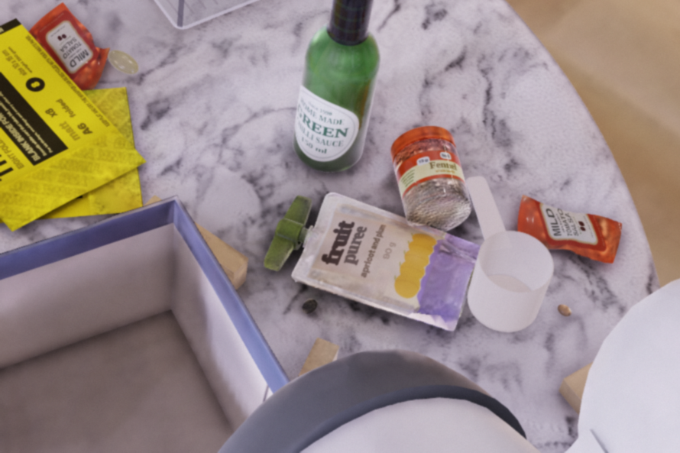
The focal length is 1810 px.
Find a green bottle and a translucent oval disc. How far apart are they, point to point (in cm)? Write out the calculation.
Green bottle: pixel (326, 137), depth ≈ 117.9 cm
Translucent oval disc: pixel (121, 59), depth ≈ 123.3 cm
Offset across the image ≈ 15.1 cm
Depth offset = 123.3 - 117.9 = 5.4 cm
Total distance = √(offset across the image² + depth offset²) = √(15.1² + 5.4²) = 16.0 cm
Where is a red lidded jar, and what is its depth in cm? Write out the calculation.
Pixel: (442, 190)
Edge pixels: (400, 193), (464, 177)
Size in pixels = √((464 - 400)² + (193 - 177)²) = 66 px
True size ≈ 4.3 cm
Distance = focal length · true size / size in pixels = 1810 · 4.3 / 66 = 117.9 cm
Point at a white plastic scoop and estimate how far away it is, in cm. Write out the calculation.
Pixel: (505, 300)
Edge pixels: (478, 254), (550, 253)
Size in pixels = √((550 - 478)² + (254 - 253)²) = 72 px
True size ≈ 4.5 cm
Distance = focal length · true size / size in pixels = 1810 · 4.5 / 72 = 113.1 cm
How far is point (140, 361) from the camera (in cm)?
109.8
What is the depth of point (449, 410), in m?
0.53
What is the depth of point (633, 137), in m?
2.26
